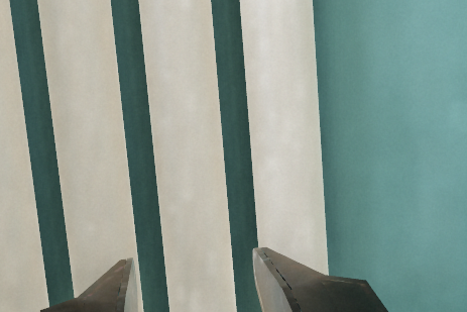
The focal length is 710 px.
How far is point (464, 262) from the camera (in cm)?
17.7
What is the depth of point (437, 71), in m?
0.17
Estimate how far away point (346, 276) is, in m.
0.18
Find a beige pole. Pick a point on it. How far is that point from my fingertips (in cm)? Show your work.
Where the fingertips would meet: pixel (194, 266), depth ≈ 13.9 cm
Beige pole: pixel (280, 123), depth ≈ 15.3 cm
Forward = object depth − fingertip depth = 15.3 − 13.9 = 1.4 cm
Right of the fingertips ≈ 1.9 cm
Down from the fingertips ≈ -3.1 cm
Distance = √(forward² + right² + down²) = √(1.4² + 1.9² + (-3.1)²) = 3.9 cm
